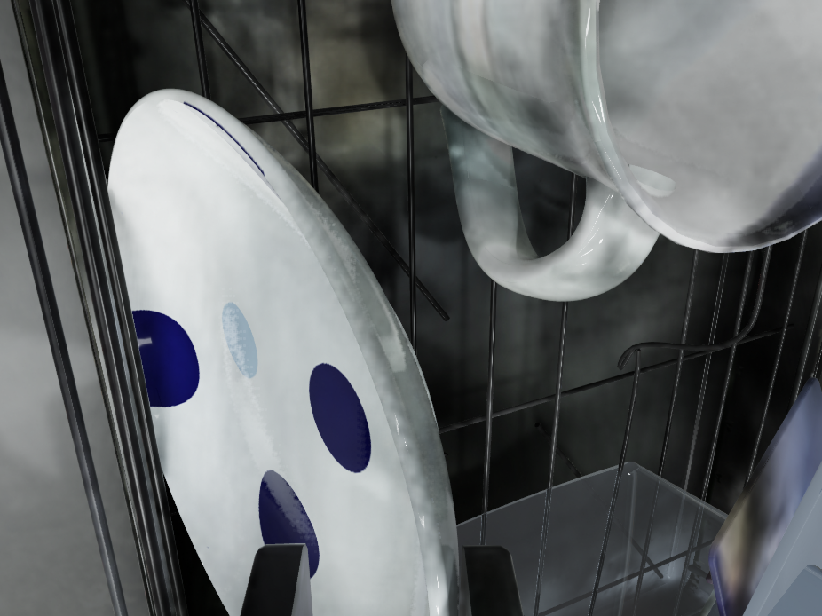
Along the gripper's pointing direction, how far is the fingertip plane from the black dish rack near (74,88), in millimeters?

roughly 86 millimeters

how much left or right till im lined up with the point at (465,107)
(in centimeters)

right: 1.7 centimeters

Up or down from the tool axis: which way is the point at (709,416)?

down

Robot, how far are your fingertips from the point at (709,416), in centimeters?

roughly 29.8 centimeters

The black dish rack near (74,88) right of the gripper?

no

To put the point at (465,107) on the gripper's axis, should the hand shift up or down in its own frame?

up

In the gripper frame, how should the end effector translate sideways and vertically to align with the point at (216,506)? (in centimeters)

left: 4.9 centimeters; down: 5.1 centimeters

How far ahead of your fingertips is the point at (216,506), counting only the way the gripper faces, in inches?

roughly 3.2 inches

